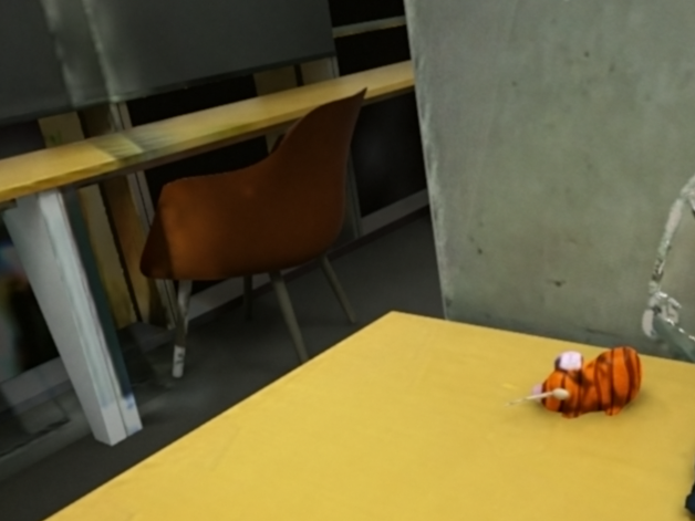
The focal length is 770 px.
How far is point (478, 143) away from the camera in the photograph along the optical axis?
2.053ft

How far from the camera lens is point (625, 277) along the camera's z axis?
0.575m

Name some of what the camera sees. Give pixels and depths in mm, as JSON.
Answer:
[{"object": "orange tiger toy", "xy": [612, 372], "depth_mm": 497}]

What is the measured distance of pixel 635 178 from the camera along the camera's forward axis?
0.544m

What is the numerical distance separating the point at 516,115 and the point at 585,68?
6.9 centimetres

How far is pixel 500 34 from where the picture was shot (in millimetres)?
581

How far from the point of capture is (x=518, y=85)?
58.5 cm

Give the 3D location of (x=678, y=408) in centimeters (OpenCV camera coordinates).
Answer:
(22.5, 10.1, 49.4)

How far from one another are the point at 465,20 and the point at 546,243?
18.5 cm

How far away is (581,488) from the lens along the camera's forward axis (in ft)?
1.418

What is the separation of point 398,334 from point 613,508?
30.5cm

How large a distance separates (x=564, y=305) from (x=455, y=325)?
10.8cm

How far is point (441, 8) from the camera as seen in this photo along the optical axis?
60.9cm

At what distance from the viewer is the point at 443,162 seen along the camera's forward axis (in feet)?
2.152

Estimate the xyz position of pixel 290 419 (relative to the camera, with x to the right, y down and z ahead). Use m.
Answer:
(-0.041, 0.119, 0.572)
